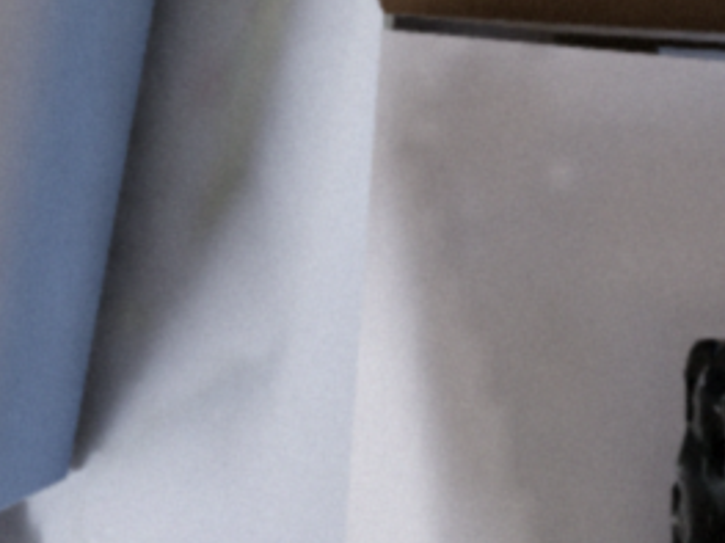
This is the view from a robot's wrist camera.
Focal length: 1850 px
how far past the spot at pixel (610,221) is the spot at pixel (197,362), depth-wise roughly 0.105 meters
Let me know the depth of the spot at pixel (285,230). roughly 0.228 meters
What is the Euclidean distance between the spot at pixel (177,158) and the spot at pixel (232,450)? roughly 0.037 meters
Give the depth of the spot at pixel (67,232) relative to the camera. roughly 0.219 meters
